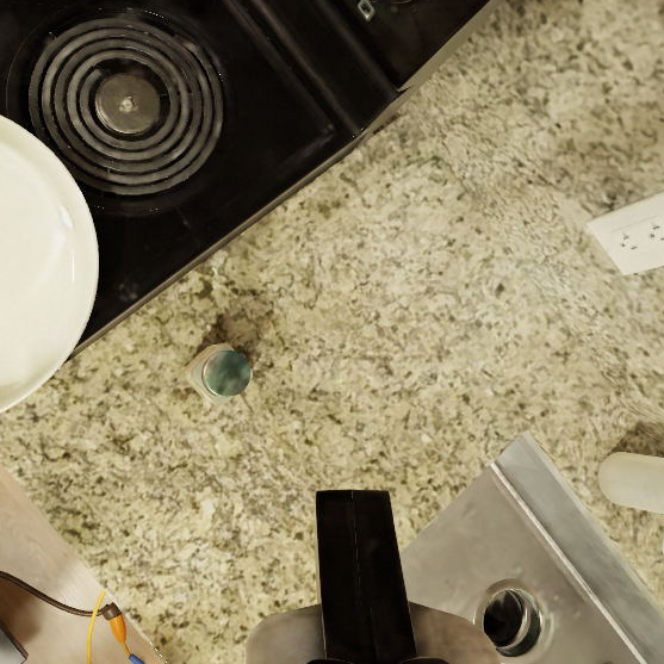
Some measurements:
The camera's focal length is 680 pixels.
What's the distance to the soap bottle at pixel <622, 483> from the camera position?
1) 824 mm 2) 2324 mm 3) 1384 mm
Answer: 1
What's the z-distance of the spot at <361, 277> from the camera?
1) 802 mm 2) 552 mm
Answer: 1
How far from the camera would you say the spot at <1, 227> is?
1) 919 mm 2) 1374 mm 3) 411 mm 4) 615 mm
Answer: 4
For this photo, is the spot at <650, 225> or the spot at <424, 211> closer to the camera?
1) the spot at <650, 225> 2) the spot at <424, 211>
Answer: 1
